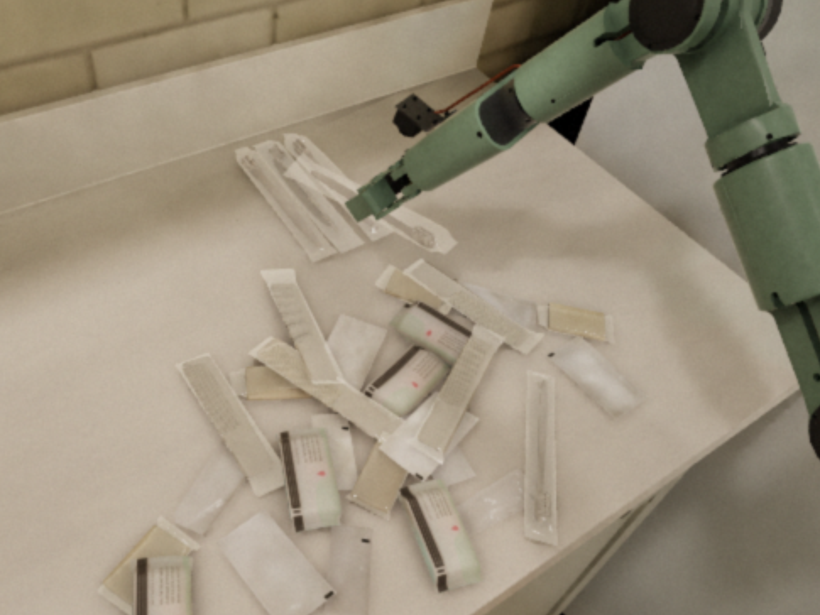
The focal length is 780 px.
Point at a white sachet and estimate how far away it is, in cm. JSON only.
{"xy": [271, 571], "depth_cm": 60.3}
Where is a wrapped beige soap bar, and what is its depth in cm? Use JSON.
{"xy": [115, 585], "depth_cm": 58.2}
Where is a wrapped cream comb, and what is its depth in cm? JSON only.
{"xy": [262, 462], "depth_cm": 65.9}
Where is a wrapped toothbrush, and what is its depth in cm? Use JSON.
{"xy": [413, 228], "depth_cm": 74.7}
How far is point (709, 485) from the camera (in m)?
1.104
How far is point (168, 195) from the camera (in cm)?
85.3
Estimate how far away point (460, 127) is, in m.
0.596
